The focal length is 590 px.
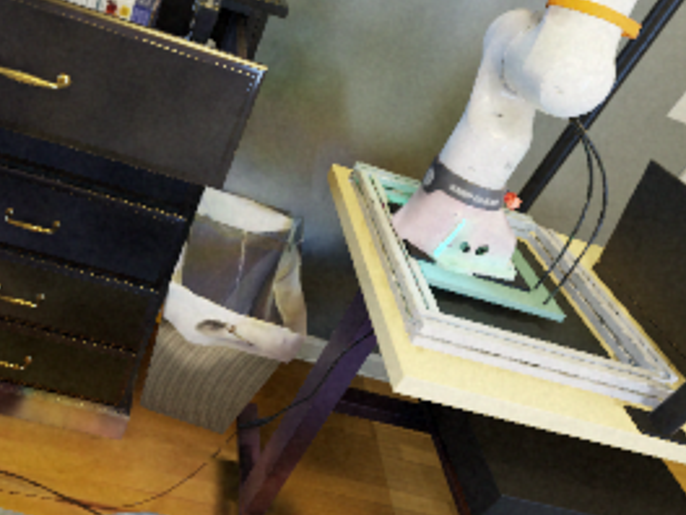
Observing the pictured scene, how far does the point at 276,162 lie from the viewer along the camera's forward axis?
1654 millimetres

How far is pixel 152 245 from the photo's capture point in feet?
3.848

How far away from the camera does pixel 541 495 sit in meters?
1.168

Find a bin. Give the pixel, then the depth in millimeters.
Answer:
(224,313), 1359 millimeters

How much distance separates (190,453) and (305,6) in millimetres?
1209

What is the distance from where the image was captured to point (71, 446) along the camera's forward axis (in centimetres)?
143.9

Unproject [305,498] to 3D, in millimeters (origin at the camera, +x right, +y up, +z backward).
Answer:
(-120, -658, -1681)

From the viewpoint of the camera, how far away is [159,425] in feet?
5.311

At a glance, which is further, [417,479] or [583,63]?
[417,479]

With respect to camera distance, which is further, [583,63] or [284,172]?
[284,172]

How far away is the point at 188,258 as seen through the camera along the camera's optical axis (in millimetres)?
1735

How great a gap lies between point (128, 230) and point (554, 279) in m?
0.869

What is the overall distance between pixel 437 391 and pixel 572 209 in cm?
121.3

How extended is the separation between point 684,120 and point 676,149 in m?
0.089

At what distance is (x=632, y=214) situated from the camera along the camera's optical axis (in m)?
1.339

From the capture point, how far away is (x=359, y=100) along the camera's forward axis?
5.200ft

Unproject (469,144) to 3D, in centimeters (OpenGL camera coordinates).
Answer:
(18.2, 17.7, -96.3)
